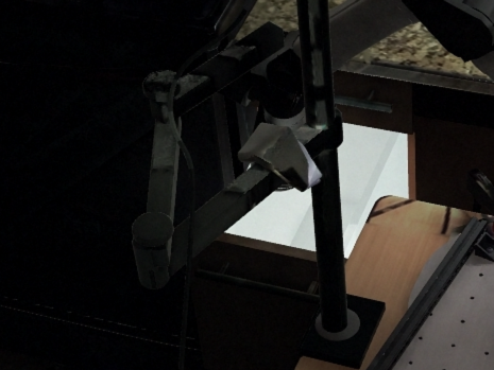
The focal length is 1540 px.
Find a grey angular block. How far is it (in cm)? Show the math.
Pixel: (270, 147)
Opposite edges: (249, 136), (320, 172)
Size in pixels = sqrt((320 - 249)^2 + (172 - 136)^2) = 80 px
Actual size ≈ 8.5 cm
Distance from the camera = focal length * actual size / size in pixels = 1540 * 8.5 / 80 = 163.6 cm
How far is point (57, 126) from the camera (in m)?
2.333
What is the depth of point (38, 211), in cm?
250.2
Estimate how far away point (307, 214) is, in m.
2.503
